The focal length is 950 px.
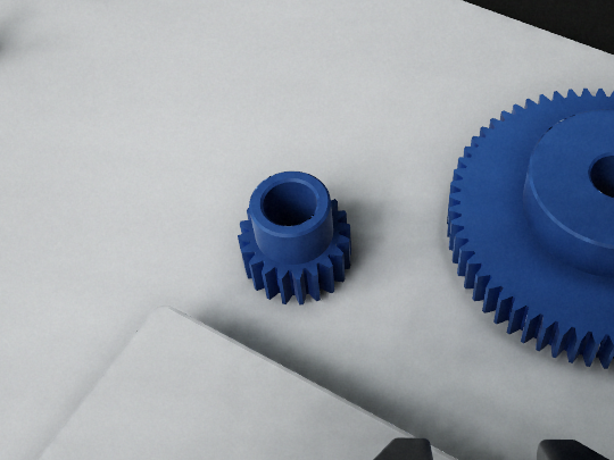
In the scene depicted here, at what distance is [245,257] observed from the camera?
0.619 ft

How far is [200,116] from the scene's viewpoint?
221 mm

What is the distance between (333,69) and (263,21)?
25 mm

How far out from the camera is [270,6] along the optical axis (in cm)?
24.0

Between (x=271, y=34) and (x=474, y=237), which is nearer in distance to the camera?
(x=474, y=237)

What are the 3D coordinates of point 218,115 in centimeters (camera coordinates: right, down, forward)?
(-2.1, -2.7, 22.1)

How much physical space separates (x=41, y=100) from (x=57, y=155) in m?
0.018

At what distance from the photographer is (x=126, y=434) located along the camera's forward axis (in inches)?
6.47

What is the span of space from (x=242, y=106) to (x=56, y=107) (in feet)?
0.147

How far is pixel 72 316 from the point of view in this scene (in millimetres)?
194

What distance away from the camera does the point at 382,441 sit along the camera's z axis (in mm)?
160

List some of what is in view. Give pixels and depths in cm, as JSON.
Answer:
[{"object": "small blue gear", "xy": [282, 242], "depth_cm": 17.8}, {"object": "large blue gear", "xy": [580, 241], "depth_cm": 17.3}]

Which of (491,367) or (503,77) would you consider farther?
(503,77)

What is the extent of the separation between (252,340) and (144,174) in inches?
1.95

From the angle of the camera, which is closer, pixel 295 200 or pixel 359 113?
pixel 295 200

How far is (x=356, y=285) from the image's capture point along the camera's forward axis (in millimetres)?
193

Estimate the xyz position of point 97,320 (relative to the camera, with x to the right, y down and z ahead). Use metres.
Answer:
(-0.043, 0.018, 0.193)

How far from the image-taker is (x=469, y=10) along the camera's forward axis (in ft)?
0.768
